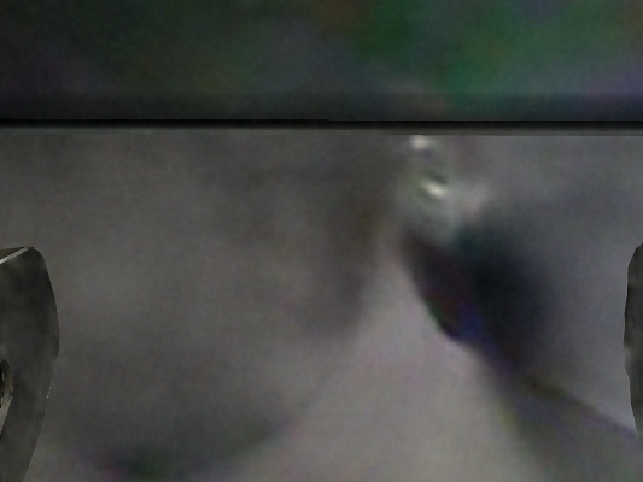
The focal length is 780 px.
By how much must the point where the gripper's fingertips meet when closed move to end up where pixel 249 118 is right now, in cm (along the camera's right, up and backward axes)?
(-0.8, 1.6, 2.5)

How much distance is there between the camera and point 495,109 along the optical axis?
0.220 ft

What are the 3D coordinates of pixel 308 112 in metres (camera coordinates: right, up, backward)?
(-0.001, 0.011, -0.068)

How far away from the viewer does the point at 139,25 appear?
0.218 ft

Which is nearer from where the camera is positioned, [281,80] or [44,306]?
[281,80]

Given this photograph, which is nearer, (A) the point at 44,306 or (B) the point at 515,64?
(B) the point at 515,64

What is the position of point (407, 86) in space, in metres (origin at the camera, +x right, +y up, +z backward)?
(0.007, 0.013, -0.066)

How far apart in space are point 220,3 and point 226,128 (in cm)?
1.1

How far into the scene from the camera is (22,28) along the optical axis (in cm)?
6.7

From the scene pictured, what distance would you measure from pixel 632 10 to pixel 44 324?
0.071 m

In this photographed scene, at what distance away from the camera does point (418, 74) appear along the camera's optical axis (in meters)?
0.066

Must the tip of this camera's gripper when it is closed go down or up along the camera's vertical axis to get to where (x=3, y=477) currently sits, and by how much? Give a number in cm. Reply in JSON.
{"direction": "down", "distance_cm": 1.9}

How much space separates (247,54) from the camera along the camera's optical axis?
67mm

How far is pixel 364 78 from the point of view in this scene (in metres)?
0.067

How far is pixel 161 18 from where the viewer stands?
2.62 inches

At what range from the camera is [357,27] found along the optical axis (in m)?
0.066

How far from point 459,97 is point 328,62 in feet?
0.038

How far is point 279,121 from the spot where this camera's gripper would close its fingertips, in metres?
0.030

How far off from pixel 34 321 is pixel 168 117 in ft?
0.113

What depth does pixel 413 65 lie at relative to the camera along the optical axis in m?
0.066

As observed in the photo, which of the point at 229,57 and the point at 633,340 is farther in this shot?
the point at 633,340

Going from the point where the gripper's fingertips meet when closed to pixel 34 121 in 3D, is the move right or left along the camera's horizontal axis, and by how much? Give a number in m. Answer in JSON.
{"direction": "left", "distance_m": 0.027}

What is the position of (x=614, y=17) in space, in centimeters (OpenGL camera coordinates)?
(2.5, 1.9, -6.5)
